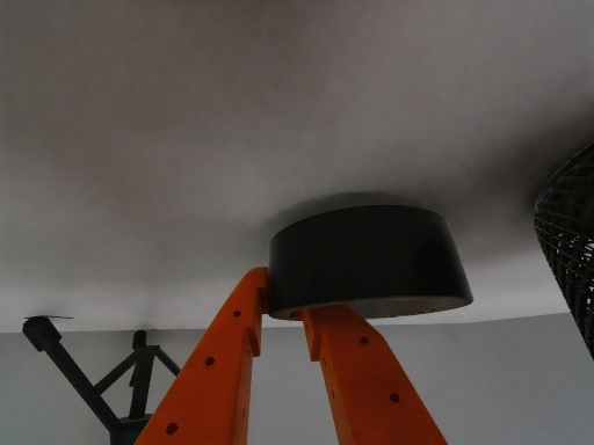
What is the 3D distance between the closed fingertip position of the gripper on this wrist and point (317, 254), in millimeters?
22

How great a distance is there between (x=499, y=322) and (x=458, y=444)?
0.935 feet

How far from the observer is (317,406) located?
0.386m

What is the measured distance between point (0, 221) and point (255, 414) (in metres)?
0.394

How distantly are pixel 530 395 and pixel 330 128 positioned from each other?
0.786m

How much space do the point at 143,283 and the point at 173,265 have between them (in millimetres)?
35

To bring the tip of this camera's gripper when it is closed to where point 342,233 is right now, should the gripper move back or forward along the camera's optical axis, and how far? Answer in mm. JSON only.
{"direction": "back", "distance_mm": 22}

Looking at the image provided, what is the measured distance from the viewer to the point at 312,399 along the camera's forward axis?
387 mm

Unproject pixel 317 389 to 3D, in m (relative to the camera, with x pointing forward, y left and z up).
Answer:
(0.395, -0.031, -0.255)

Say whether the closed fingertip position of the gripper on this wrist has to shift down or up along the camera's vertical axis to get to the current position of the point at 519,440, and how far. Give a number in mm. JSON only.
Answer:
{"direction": "down", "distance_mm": 395}

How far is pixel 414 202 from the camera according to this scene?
6.2 cm

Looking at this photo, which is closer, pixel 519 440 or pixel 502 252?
pixel 502 252

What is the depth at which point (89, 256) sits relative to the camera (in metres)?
0.085

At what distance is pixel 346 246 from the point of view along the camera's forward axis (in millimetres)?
48

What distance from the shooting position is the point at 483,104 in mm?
37

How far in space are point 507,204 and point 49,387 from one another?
0.449 metres

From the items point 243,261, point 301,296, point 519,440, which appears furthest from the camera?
point 519,440

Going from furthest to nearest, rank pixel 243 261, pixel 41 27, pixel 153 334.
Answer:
pixel 153 334, pixel 243 261, pixel 41 27

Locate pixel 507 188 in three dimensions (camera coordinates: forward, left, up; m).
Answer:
(0.058, -0.047, 0.008)

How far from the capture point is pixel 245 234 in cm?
7.4

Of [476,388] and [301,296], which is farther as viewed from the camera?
[476,388]

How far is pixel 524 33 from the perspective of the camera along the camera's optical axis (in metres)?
0.028

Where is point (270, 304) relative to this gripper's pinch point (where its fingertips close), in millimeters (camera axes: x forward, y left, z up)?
(-13, 12, -6)

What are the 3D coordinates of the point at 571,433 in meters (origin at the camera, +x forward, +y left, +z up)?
(0.533, -0.565, -0.436)

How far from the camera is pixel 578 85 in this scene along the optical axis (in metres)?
0.034

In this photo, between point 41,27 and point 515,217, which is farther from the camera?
point 515,217

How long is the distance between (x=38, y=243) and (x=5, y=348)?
36.7cm
